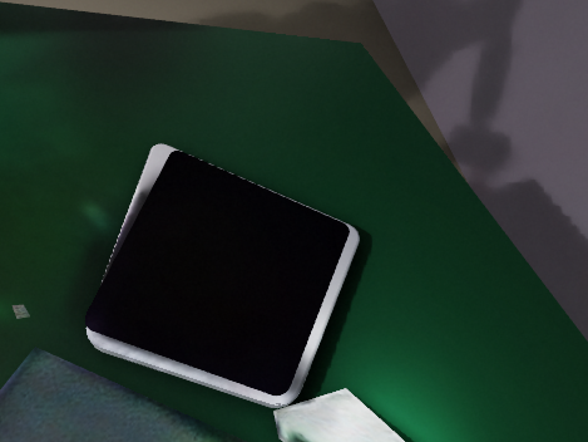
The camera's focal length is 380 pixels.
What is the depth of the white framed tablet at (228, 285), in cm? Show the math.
Actual size ≈ 13.2 cm
Endpoints: (116, 241), (327, 324)
Apparent size = √((327 − 116)² + (324 − 241)²) = 227 px
Depth = focal length × actual size ÷ apparent size = 380 × 13.2 ÷ 227 = 22.1 cm
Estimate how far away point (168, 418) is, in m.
0.179
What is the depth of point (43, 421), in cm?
16.9
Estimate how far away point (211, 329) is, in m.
0.201
